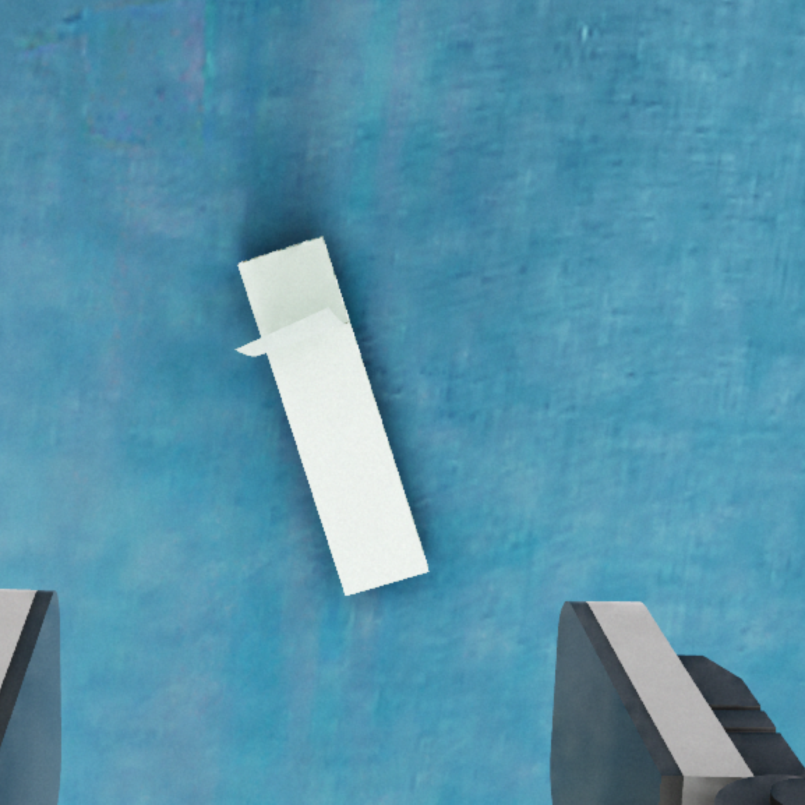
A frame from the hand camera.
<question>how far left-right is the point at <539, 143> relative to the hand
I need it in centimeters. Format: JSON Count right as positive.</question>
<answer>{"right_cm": 5.7}</answer>
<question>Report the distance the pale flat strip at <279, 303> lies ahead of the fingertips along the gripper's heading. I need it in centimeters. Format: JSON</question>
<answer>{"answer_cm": 21.4}</answer>
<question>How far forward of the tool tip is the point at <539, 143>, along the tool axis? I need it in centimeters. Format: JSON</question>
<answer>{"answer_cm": 22.6}</answer>
